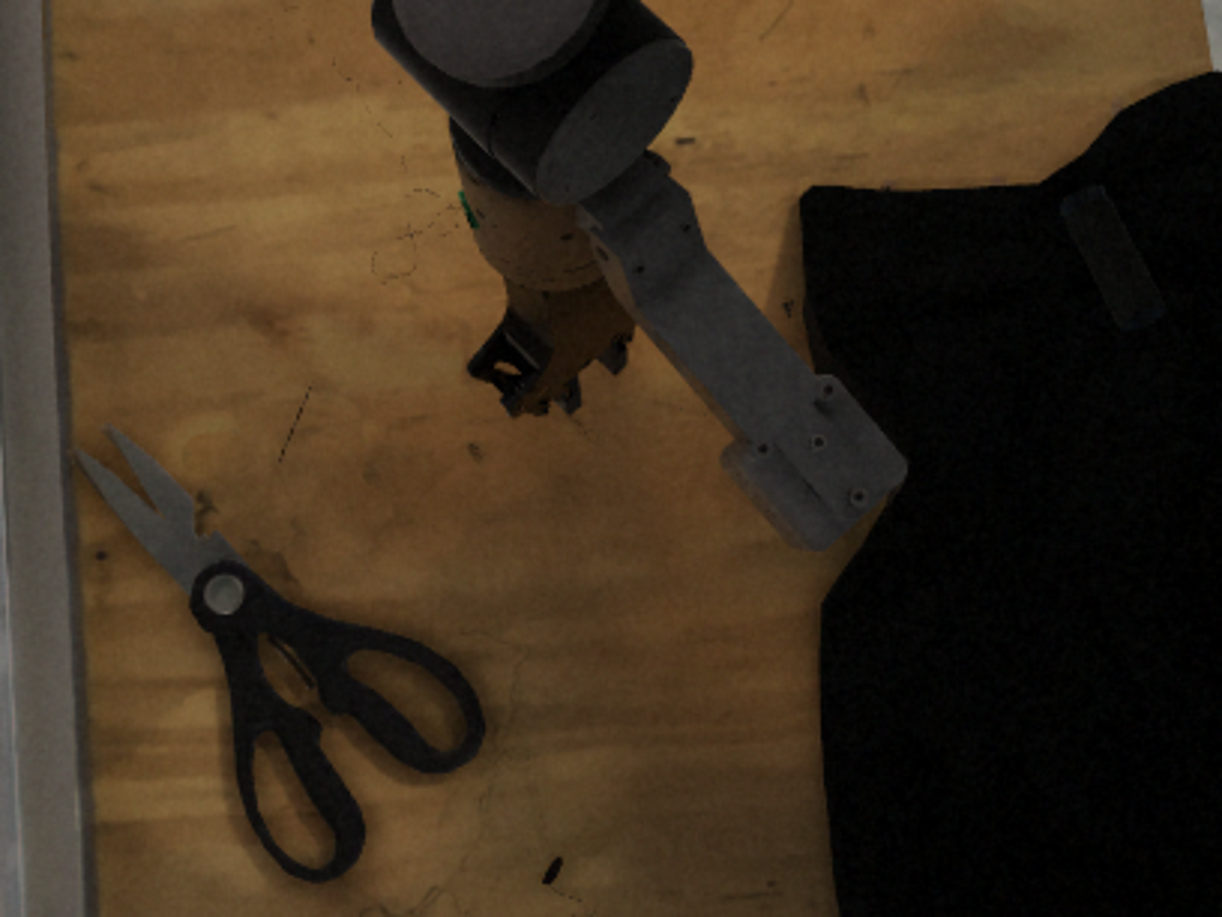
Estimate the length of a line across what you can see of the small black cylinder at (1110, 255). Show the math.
Actual size: about 6.1 cm
Endpoints: (1077, 192), (1146, 324)
Apparent size = sqrt((1146 - 1077)^2 + (324 - 192)^2) = 149 px
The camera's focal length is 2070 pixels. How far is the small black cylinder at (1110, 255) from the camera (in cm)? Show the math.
Depth = focal length * actual size / apparent size = 2070 * 6.1 / 149 = 84.7 cm
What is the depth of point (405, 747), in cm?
82.9
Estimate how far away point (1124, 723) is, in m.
0.811
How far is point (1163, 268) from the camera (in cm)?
86.2
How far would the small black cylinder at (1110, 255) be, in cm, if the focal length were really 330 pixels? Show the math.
Depth = focal length * actual size / apparent size = 330 * 6.1 / 149 = 13.5 cm
